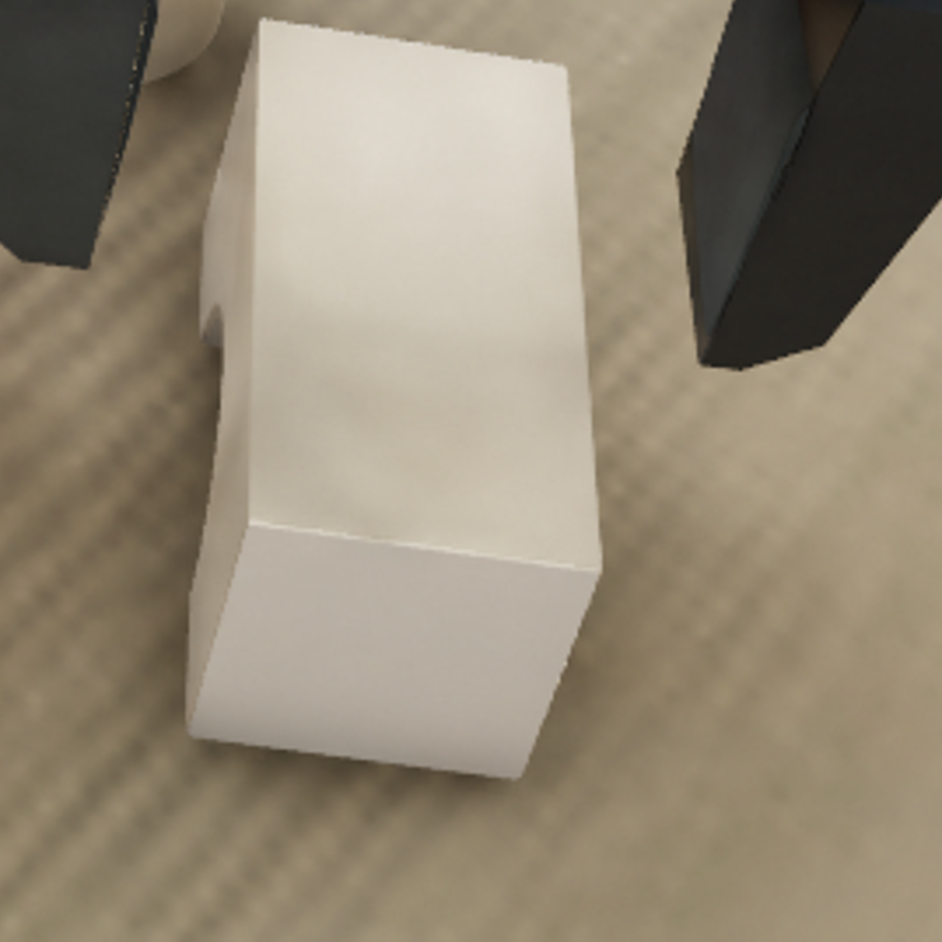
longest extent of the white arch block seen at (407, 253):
6.7 cm
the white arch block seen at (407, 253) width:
3.2 cm
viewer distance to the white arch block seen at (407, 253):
33.5 cm
